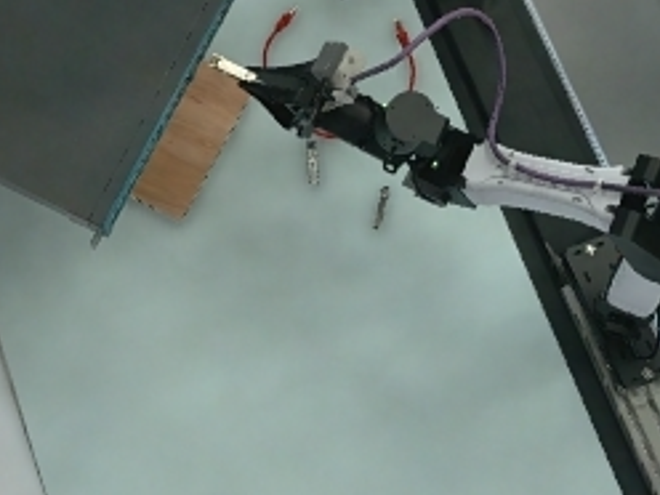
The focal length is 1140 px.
Compute the norm of the vector from pixel (648,227) to pixel (19,54). Report lengths in m. Tell me briefly.
The distance is about 0.70m.
In terms of depth, which comes first from the camera: pixel (648,227) or pixel (528,216)? Tell me briefly.
The closer one is pixel (648,227).
Which has the lower depth value, pixel (536,174) or pixel (648,75)? Tell me briefly.
pixel (536,174)
